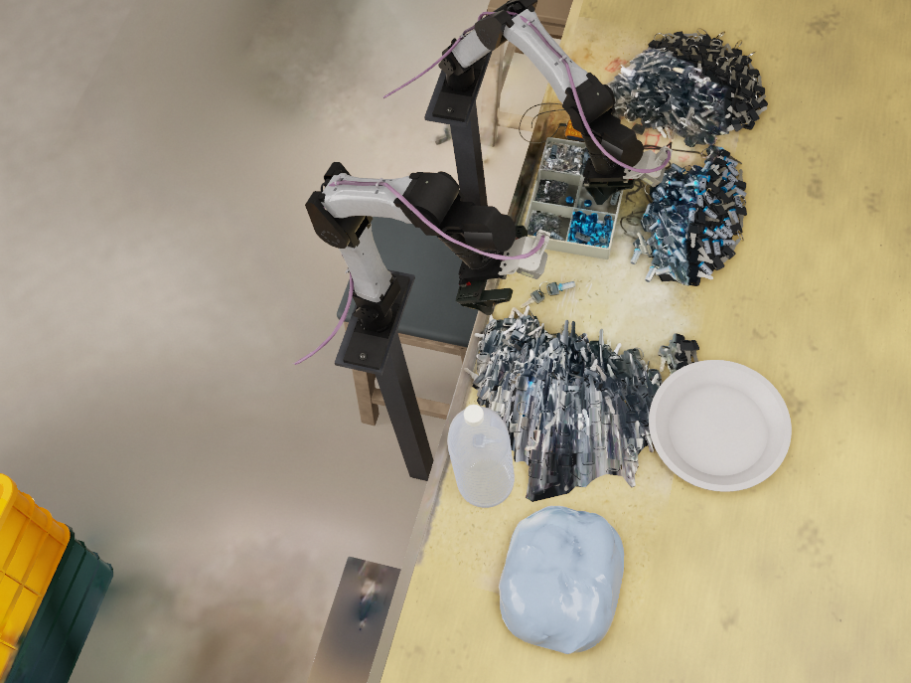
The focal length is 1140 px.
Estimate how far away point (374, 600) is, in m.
2.26
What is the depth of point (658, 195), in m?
2.37
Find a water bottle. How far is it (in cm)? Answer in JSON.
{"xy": [484, 452], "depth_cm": 186.4}
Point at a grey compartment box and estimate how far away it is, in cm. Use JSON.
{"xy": [577, 205], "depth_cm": 239.8}
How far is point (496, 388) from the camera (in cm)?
217.2
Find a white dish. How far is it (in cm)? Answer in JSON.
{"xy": [739, 445], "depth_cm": 211.0}
